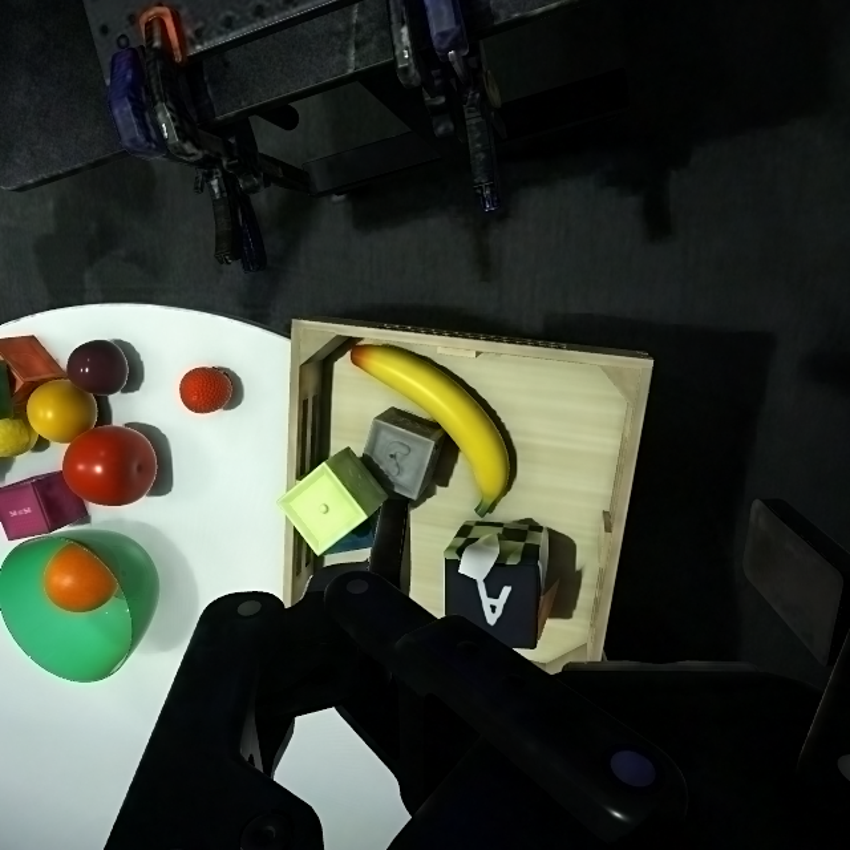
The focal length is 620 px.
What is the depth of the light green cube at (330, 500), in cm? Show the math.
True span ≈ 7.4 cm
Edges: (296, 528), (369, 471)
Span in pixels = √((369 − 296)² + (528 − 471)²) = 93 px
Depth = focal length × true span / span in pixels = 620 × 7.4 / 93 = 49.3 cm
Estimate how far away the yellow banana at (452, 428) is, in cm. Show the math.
True span ≈ 15.5 cm
Edges: (385, 346), (503, 489)
Span in pixels = √((503 − 385)² + (489 − 346)²) = 185 px
Depth = focal length × true span / span in pixels = 620 × 15.5 / 185 = 51.9 cm
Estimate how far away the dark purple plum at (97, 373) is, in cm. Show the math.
True span ≈ 5.2 cm
Edges: (97, 340), (97, 395)
Span in pixels = 395 − 340 = 55 px
Depth = focal length × true span / span in pixels = 620 × 5.2 / 55 = 58.6 cm
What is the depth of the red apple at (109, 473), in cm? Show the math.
True span ≈ 7.6 cm
Edges: (109, 425), (109, 506)
Span in pixels = 506 − 425 = 81 px
Depth = focal length × true span / span in pixels = 620 × 7.6 / 81 = 58.2 cm
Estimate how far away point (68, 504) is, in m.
0.645
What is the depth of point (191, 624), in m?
0.663
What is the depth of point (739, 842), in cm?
6.8
